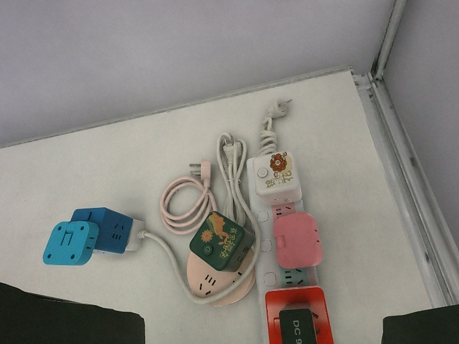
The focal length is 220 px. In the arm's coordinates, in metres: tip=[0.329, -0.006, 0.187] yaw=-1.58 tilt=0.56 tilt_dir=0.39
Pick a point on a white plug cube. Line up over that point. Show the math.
White plug cube: at (278, 189)
Going straight down, the gripper lands at: (295, 289)
Offset right in the picture ≈ -0.012 m
Offset up in the picture ≈ 0.111 m
Picture right, in the arm's axes = (cos(yaw), sin(yaw)) = (cos(-1.58), sin(-1.58)) = (-0.009, -1.000)
Picture up, in the arm's axes = (-sin(yaw), cos(yaw)) = (1.000, -0.009)
Move = offset right × picture right + offset up × picture up = -0.012 × (-0.009, -1.000) + 0.111 × (1.000, -0.009) = (0.111, 0.011) m
New position = tip + move = (0.329, -0.006) + (0.111, 0.011) = (0.440, 0.005) m
Length of the move = √(0.111² + 0.011²) = 0.112 m
Lined up before the move (within 0.02 m)? 0.112 ≥ 0.02, so no
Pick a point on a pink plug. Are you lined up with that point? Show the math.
Pink plug: at (299, 245)
Going straight down, the gripper lands at: (295, 289)
Offset right in the picture ≈ 0.007 m
Offset up in the picture ≈ 0.047 m
Picture right, in the arm's axes = (cos(yaw), sin(yaw)) = (cos(-1.58), sin(-1.58)) = (-0.009, -1.000)
Picture up, in the arm's axes = (-sin(yaw), cos(yaw)) = (1.000, -0.009)
Move = offset right × picture right + offset up × picture up = 0.007 × (-0.009, -1.000) + 0.047 × (1.000, -0.009) = (0.047, -0.007) m
New position = tip + move = (0.329, -0.006) + (0.047, -0.007) = (0.376, -0.013) m
Length of the move = √(0.047² + (-0.007)²) = 0.048 m
Lined up (within 0.02 m)? 0.048 ≥ 0.02, so no
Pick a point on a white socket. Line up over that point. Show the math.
White socket: at (134, 231)
Going straight down, the gripper lands at: (295, 289)
Offset right in the picture ≈ -0.268 m
Offset up in the picture ≈ 0.083 m
Picture right, in the arm's axes = (cos(yaw), sin(yaw)) = (cos(-1.58), sin(-1.58)) = (-0.009, -1.000)
Picture up, in the arm's axes = (-sin(yaw), cos(yaw)) = (1.000, -0.009)
Move = offset right × picture right + offset up × picture up = -0.268 × (-0.009, -1.000) + 0.083 × (1.000, -0.009) = (0.085, 0.267) m
New position = tip + move = (0.329, -0.006) + (0.085, 0.267) = (0.414, 0.261) m
Length of the move = √(0.085² + 0.267²) = 0.280 m
Lined up before the move (within 0.02 m)? 0.280 ≥ 0.02, so no
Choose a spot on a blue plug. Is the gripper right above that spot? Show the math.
Blue plug: at (106, 218)
Going straight down, the gripper lands at: (295, 289)
Offset right in the picture ≈ -0.269 m
Offset up in the picture ≈ 0.091 m
Picture right, in the arm's axes = (cos(yaw), sin(yaw)) = (cos(-1.58), sin(-1.58)) = (-0.009, -1.000)
Picture up, in the arm's axes = (-sin(yaw), cos(yaw)) = (1.000, -0.009)
Move = offset right × picture right + offset up × picture up = -0.269 × (-0.009, -1.000) + 0.091 × (1.000, -0.009) = (0.093, 0.268) m
New position = tip + move = (0.329, -0.006) + (0.093, 0.268) = (0.422, 0.262) m
Length of the move = √(0.093² + 0.268²) = 0.284 m
Lined up (within 0.02 m)? 0.284 ≥ 0.02, so no
